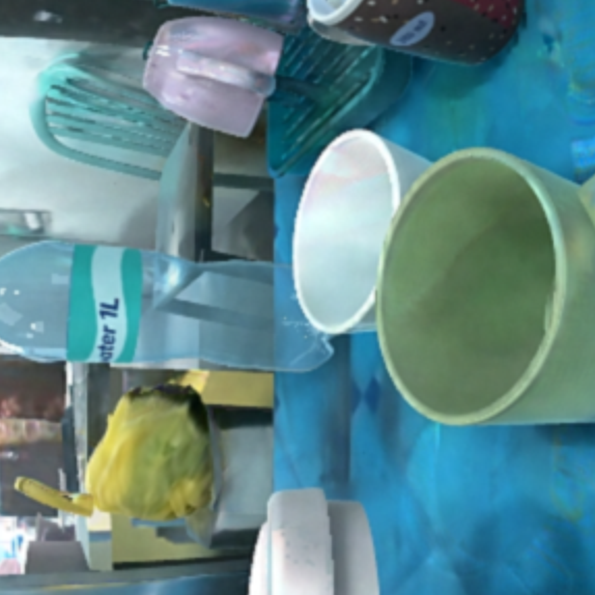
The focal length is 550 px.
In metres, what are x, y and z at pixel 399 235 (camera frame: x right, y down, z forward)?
(0.034, -0.022, 0.184)

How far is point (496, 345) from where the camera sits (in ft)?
0.67

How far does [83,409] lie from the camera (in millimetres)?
666

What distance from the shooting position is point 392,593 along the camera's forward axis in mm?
299

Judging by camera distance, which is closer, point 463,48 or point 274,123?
point 463,48

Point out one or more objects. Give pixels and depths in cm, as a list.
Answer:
- speckled mug (448, 7): 23.0 cm
- clear water bottle (160, 309): 32.3 cm
- green mug (550, 338): 11.7 cm
- yellow bag (160, 457): 56.1 cm

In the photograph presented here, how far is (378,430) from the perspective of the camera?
340 mm

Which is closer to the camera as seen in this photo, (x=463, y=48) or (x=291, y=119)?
(x=463, y=48)

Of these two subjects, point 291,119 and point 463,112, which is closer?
point 463,112

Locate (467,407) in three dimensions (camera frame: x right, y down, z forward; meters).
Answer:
(0.053, 0.033, 0.162)

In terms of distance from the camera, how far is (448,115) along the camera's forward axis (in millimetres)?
306

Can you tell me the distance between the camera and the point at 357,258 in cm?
27.7

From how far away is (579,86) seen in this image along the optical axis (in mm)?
219

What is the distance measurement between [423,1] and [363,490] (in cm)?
29.4

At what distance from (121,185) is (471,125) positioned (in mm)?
1800

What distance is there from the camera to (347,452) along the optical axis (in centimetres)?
37.1

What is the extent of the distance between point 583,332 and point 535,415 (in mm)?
30

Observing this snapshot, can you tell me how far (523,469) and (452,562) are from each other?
0.07m
